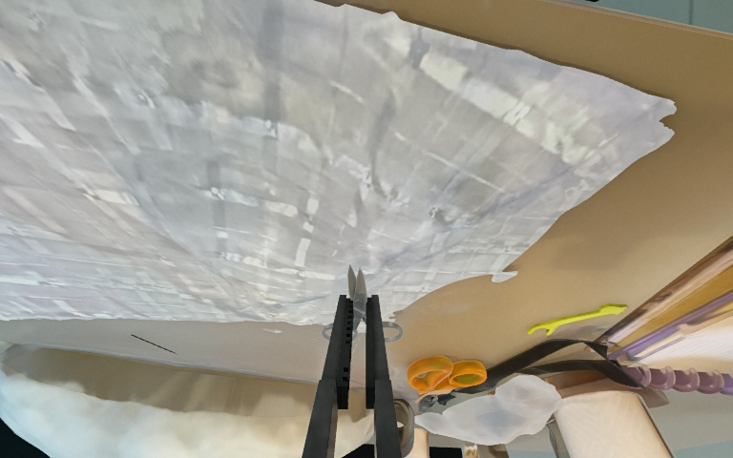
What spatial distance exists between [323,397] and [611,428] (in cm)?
36.8

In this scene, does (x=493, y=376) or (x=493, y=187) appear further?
(x=493, y=376)

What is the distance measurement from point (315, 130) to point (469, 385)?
1.058 ft

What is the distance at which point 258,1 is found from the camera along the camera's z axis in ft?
0.291

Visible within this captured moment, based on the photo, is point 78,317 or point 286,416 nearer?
point 78,317

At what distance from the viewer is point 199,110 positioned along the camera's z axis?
11.2 cm

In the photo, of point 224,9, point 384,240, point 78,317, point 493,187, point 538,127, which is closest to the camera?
point 224,9

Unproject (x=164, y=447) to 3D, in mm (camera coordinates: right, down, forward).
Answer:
(-200, 217, 281)

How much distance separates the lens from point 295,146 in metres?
0.123

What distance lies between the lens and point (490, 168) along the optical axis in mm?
129

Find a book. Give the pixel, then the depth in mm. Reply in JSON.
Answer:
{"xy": [659, 306], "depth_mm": 210}

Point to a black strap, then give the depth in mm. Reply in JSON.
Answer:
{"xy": [508, 367], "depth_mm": 303}

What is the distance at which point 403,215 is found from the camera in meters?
0.149

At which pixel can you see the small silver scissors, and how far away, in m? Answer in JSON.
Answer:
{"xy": [355, 290], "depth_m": 0.138}

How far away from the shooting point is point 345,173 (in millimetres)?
132

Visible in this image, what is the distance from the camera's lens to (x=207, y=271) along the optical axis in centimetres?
18.4

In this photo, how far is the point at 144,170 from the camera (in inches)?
5.21

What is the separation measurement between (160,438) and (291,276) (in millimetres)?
252

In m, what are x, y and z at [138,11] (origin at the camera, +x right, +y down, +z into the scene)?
(-0.073, -0.070, 0.091)

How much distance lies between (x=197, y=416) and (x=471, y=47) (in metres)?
0.384

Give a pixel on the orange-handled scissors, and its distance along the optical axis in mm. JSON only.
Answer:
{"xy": [442, 375], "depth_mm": 296}
